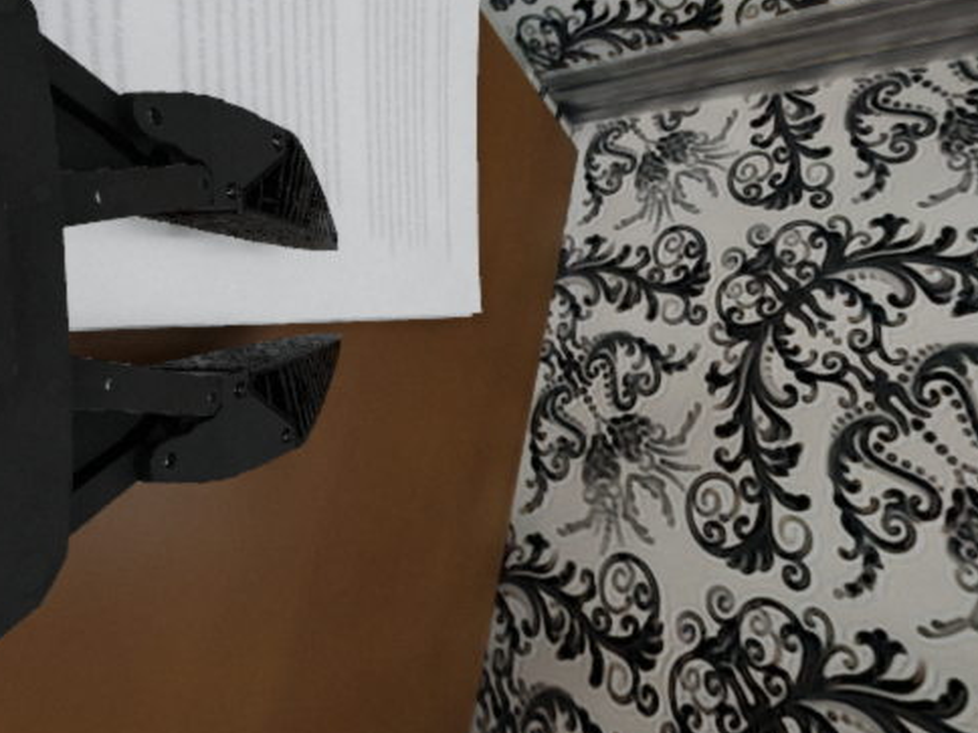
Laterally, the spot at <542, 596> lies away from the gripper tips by 6.8cm right.
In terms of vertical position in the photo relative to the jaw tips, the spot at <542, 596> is further down.
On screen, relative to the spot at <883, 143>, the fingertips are lower.
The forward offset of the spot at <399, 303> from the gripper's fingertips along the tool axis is 7.9cm.
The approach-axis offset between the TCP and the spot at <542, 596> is 16.1cm.
